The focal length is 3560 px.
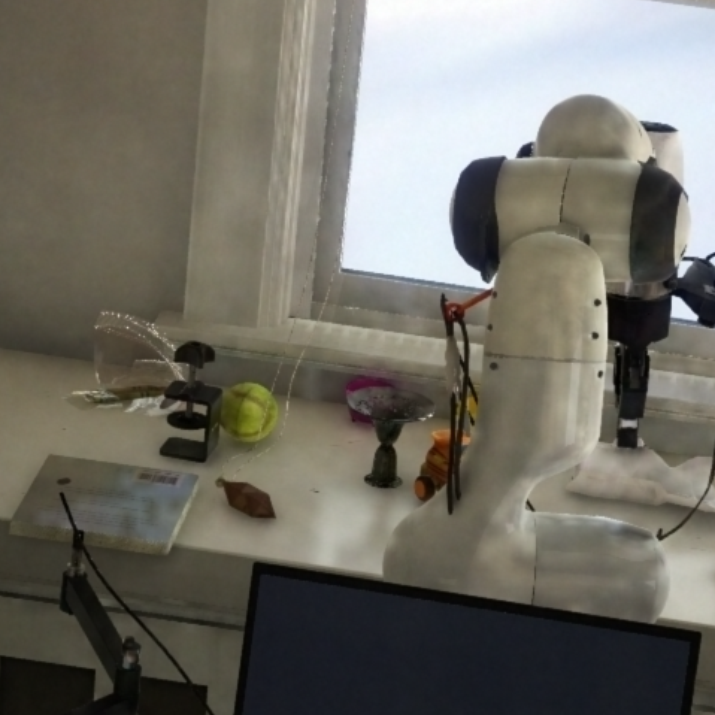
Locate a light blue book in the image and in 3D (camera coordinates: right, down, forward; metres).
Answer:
(111,508), at (-0.247, 0.152, 3.587)

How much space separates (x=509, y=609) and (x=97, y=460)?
3.181 feet

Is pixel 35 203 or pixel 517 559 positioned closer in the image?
pixel 517 559

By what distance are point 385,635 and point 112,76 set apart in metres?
1.182

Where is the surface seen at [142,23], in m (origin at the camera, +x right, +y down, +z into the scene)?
(-0.233, -0.363, 3.868)

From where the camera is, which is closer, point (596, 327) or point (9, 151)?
point (596, 327)

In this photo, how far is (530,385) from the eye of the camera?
3111mm

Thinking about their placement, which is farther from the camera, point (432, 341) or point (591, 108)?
point (432, 341)

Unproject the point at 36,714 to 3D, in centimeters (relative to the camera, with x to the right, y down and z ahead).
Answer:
(-33.1, 36.8, 368.6)

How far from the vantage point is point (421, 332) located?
3.970 m

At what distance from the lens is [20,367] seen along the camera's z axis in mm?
3967

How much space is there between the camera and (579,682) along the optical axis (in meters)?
2.852

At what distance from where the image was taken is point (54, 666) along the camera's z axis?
366.3 cm

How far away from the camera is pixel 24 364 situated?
397.7 cm

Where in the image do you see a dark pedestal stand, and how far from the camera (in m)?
(381, 467), 3.740 m

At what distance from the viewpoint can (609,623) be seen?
2.845 m

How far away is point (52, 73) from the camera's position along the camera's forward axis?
12.806 ft

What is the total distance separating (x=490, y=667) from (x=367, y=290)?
115.3 cm
